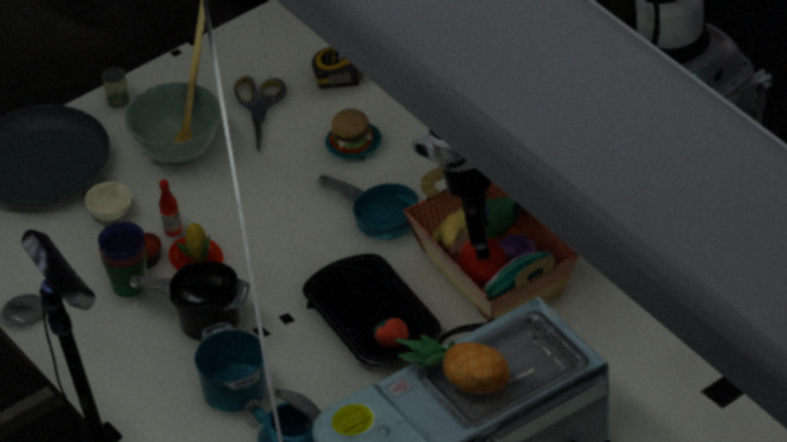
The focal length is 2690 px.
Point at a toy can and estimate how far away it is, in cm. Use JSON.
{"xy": [117, 89], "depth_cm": 486.5}
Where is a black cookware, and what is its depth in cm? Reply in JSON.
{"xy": [206, 282], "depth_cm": 443.3}
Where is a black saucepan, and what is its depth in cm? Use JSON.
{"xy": [217, 315], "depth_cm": 442.1}
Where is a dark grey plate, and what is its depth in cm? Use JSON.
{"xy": [28, 157], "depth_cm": 481.9}
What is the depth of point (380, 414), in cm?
404.3
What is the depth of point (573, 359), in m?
4.103
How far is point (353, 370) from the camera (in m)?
4.399
